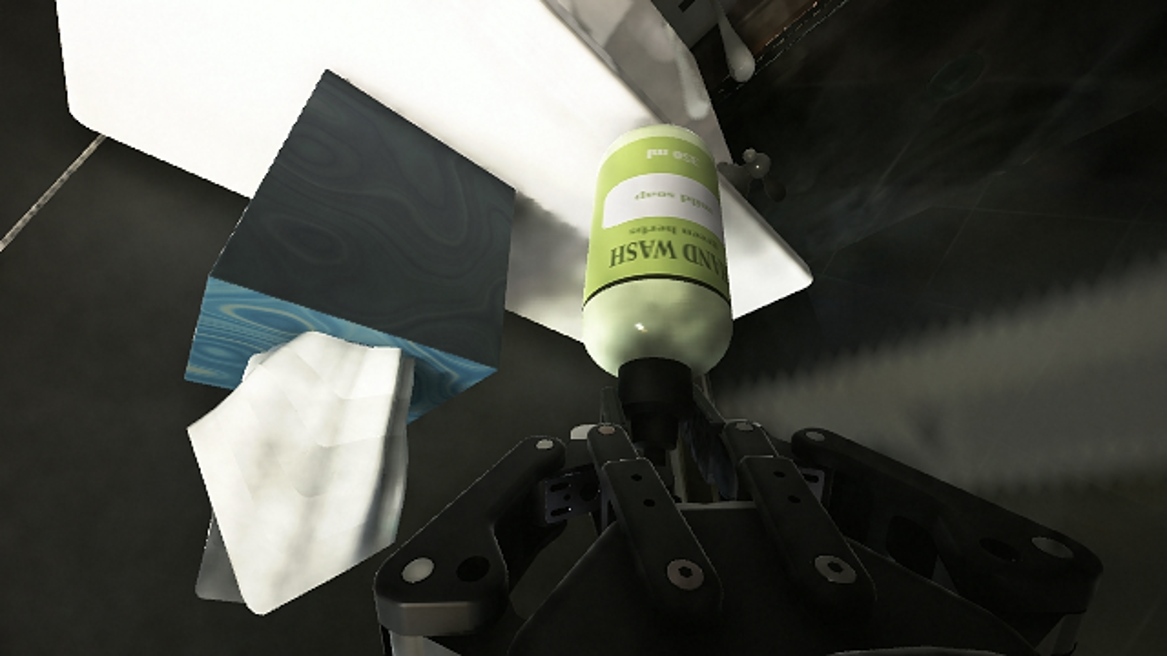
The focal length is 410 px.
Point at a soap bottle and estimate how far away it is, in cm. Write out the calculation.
Position in the image: (657, 235)
Edges: (582, 313), (732, 313)
Size in pixels = 732 - 582 = 150 px
True size ≈ 5.8 cm
Depth = focal length * true size / size in pixels = 410 * 5.8 / 150 = 15.9 cm
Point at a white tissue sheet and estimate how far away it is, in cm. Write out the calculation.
Position in the image: (303, 465)
Edges: (286, 603), (306, 331)
Size in pixels = sqrt((306 - 286)^2 + (603 - 331)^2) = 273 px
True size ≈ 10.0 cm
Depth = focal length * true size / size in pixels = 410 * 10.0 / 273 = 15.0 cm
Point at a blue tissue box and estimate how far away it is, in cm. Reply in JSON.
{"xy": [352, 212], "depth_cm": 18.0}
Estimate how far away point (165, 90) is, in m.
0.209
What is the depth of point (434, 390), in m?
0.220
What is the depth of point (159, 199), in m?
0.253
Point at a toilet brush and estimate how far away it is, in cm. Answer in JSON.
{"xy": [737, 55], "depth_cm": 56.1}
